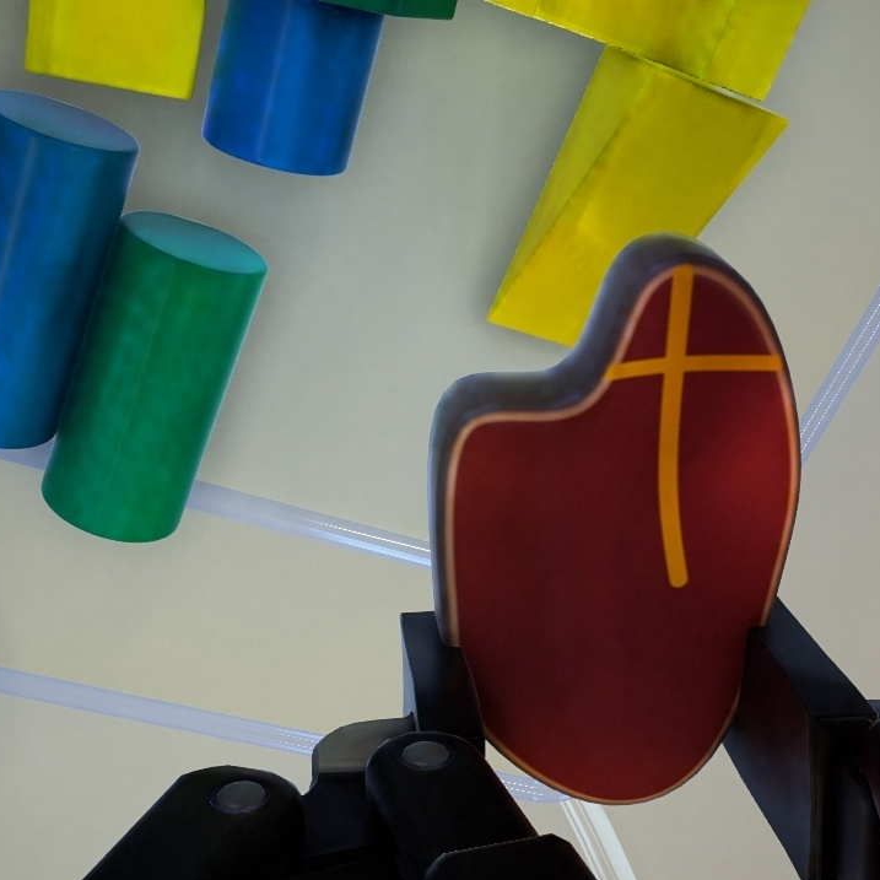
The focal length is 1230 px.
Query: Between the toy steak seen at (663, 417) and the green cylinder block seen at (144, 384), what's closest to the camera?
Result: toy steak
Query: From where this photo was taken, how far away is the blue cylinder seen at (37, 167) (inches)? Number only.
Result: 8.1
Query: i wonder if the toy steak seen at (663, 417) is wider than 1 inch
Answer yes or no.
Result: yes
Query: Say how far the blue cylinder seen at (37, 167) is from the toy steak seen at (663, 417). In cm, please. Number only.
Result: 11.9
